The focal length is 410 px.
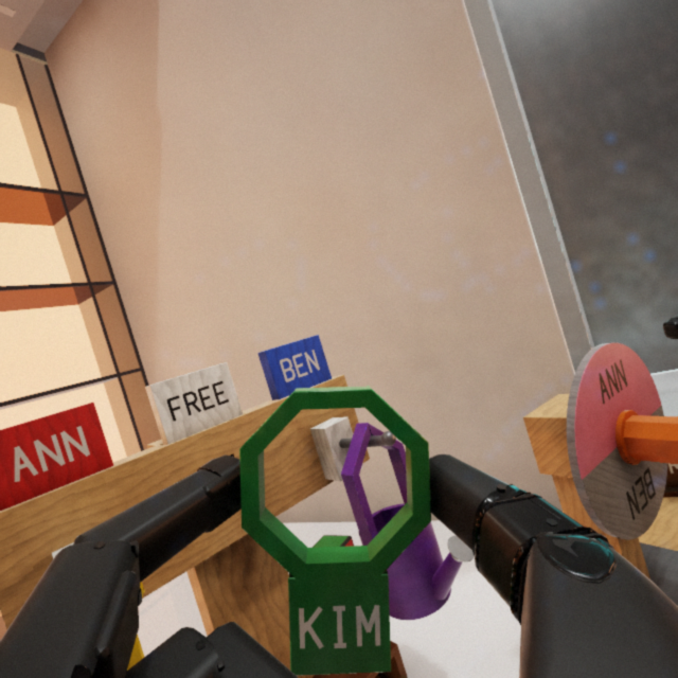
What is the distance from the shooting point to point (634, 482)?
24.9cm

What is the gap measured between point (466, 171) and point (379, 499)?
37.3 centimetres

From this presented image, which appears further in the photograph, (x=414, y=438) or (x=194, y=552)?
(x=194, y=552)

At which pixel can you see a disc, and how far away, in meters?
(593, 399), 0.235 meters

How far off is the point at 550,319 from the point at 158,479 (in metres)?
0.338

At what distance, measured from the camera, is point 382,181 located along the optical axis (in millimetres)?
428

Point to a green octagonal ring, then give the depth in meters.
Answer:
(319, 602), 0.123 meters

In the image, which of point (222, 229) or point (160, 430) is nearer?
point (160, 430)

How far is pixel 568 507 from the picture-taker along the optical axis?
0.282 m

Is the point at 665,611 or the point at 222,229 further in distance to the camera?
the point at 222,229

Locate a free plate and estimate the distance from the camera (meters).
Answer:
(173,409), 0.218 meters

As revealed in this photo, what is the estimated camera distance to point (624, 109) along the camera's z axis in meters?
1.032

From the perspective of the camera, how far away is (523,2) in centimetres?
109.0

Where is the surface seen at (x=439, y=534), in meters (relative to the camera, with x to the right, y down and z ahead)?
(0.105, 0.205, 0.434)

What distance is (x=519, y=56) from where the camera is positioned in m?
1.112

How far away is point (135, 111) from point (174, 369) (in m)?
0.378

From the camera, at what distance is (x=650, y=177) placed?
1.029 metres

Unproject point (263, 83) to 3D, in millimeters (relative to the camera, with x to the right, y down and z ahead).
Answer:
(-88, -297, 479)

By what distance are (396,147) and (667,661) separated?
16.81 inches

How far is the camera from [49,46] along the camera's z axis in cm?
66.4
